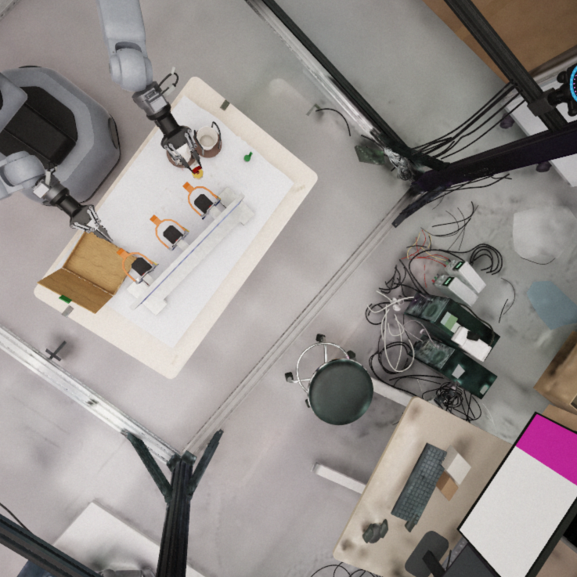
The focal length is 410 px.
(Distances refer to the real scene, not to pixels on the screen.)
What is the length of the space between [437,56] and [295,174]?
138.0cm

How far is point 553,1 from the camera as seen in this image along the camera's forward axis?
1.848m

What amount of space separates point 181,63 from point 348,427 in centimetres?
217.8

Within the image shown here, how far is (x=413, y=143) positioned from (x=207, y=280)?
1511mm

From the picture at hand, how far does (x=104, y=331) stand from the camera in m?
1.555

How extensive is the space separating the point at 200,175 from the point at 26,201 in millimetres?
1243

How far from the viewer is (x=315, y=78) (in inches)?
87.31

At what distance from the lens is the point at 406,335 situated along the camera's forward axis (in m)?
2.472

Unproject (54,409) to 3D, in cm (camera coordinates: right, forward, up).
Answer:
(-119.7, 213.2, -62.0)

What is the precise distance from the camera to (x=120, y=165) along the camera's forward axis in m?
2.076

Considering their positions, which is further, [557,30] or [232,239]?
[557,30]

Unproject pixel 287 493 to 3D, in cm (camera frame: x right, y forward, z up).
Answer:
(-0.4, 242.6, -119.9)

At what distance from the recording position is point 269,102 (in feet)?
7.164

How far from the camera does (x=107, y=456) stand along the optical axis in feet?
7.239

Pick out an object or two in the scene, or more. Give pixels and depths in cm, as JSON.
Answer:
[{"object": "cradle", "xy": [170, 234], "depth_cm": 140.3}]

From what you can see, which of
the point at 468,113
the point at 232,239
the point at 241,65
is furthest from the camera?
the point at 468,113

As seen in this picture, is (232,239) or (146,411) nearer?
(232,239)

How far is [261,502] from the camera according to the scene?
2.399 meters
